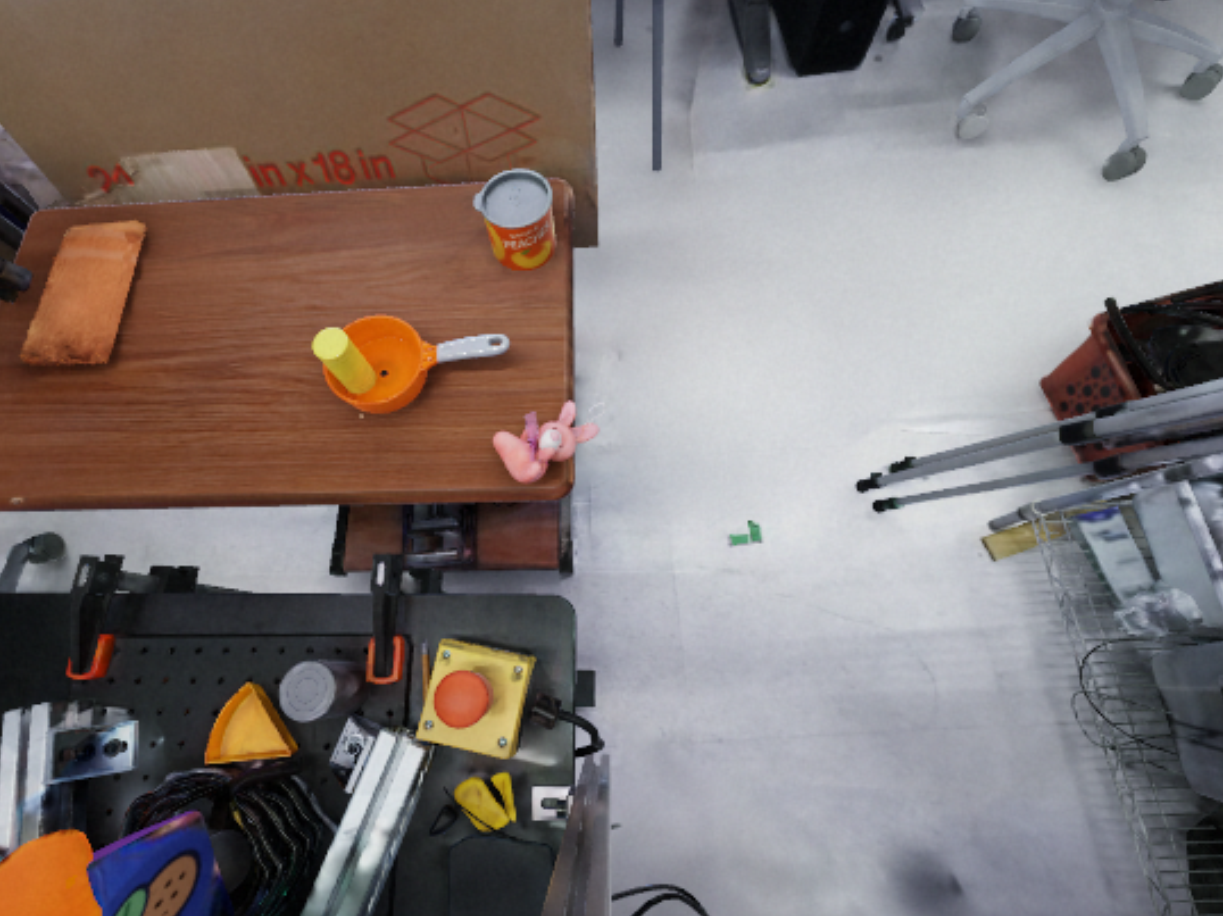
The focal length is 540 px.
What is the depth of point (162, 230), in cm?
57.6
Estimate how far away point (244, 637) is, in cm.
47.5
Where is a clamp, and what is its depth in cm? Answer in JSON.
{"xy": [85, 653], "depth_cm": 46.7}
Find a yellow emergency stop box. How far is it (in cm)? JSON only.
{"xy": [464, 683], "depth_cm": 36.4}
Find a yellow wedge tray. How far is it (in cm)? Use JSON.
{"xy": [235, 739], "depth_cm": 44.5}
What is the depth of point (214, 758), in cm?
43.7
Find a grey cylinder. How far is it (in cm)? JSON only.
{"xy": [342, 696], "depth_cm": 40.6}
